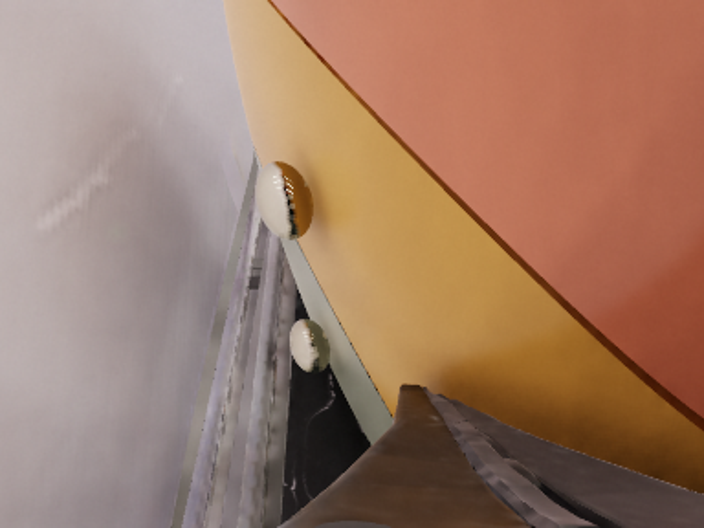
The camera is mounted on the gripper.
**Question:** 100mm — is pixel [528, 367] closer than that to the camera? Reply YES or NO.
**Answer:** YES

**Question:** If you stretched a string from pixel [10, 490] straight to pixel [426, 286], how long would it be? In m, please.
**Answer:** 0.14m

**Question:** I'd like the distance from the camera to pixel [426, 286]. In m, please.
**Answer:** 0.08m

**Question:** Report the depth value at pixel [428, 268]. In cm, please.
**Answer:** 8cm

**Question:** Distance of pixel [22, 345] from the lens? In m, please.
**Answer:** 0.15m

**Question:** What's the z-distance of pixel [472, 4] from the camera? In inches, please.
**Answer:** 2in

